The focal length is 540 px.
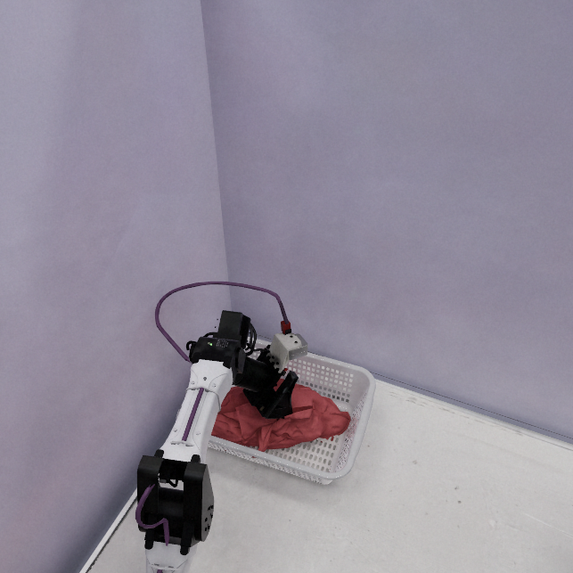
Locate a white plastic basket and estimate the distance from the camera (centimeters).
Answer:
(367, 382), 112.8 centimeters

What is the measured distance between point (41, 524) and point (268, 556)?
0.388m

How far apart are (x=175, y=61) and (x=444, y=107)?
0.420 metres

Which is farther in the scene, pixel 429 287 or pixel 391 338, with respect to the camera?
pixel 391 338

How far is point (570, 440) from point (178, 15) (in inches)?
43.90

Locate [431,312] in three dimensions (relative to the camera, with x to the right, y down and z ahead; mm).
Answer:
(290, 51, 1073)

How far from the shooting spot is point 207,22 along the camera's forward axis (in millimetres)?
881

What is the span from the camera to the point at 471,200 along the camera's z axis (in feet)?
2.880

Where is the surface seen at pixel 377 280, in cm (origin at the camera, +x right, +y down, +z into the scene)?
(18.3, -1.3, 107.8)

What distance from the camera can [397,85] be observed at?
31.90 inches

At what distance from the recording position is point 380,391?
4.037 ft

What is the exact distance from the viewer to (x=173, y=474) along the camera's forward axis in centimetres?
74.6

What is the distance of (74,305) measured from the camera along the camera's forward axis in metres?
0.789

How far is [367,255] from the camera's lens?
1.047 m

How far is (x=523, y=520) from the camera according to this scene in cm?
101.4

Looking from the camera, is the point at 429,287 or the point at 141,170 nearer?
the point at 141,170

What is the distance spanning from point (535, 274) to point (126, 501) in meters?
0.899
